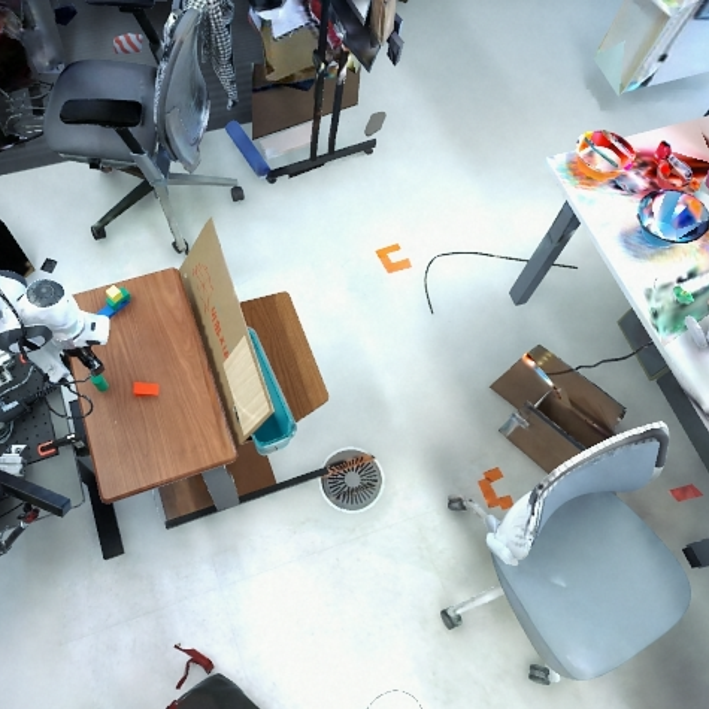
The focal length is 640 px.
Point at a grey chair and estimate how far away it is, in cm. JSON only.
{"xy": [100, 106], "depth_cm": 205.5}
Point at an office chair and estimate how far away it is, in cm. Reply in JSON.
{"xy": [569, 533], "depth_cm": 185.0}
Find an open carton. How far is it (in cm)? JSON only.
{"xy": [563, 421], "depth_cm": 235.4}
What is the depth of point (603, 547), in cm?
183.1
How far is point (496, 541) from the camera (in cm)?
178.2
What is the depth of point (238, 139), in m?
2.922
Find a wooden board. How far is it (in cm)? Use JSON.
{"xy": [247, 382], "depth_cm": 163.3}
